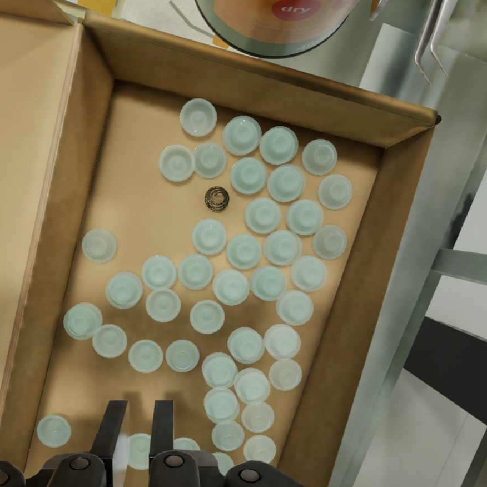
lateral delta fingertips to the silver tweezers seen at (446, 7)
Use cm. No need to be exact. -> Right: 11cm.
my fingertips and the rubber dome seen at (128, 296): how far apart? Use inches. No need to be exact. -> Approximately 2in.
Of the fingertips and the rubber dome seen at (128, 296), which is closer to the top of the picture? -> The rubber dome seen at (128, 296).
